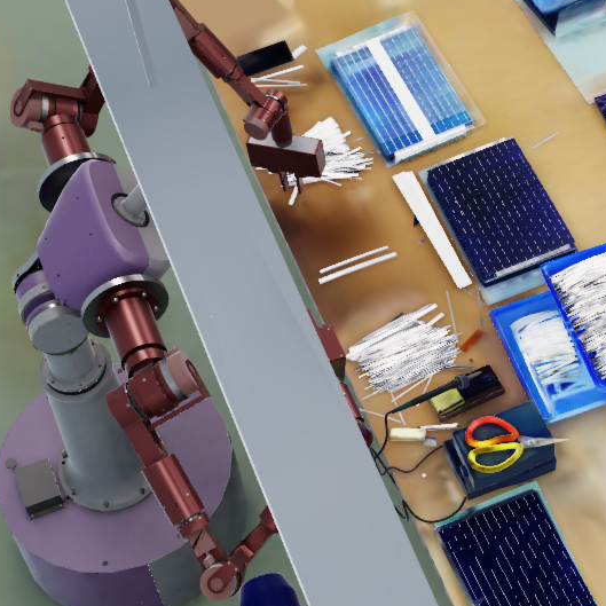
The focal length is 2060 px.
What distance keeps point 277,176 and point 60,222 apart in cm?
68.7

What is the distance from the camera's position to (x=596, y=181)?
14.829 ft

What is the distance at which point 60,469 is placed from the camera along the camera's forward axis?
4.77 m

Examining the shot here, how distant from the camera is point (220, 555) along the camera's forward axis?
390.9 centimetres

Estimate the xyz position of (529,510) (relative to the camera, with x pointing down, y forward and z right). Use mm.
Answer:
(410, 4067, 448)

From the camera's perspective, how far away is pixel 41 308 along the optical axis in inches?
163.81

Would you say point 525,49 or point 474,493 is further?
point 525,49

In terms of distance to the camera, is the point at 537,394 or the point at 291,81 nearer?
the point at 537,394

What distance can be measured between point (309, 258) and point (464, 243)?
340 mm

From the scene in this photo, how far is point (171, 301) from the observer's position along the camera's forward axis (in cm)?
538.4

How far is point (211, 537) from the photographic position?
391.0 centimetres

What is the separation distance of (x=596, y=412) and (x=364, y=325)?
20.92 inches

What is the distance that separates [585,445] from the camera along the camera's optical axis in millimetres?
4153

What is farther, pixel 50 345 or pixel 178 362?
pixel 50 345

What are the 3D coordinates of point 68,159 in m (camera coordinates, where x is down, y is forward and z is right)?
(-0.289, 4.157, -0.475)

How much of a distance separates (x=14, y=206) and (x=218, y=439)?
1.18 metres

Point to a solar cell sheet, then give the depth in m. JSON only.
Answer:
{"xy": [480, 168], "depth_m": 4.540}

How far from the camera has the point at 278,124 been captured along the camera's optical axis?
4350 millimetres
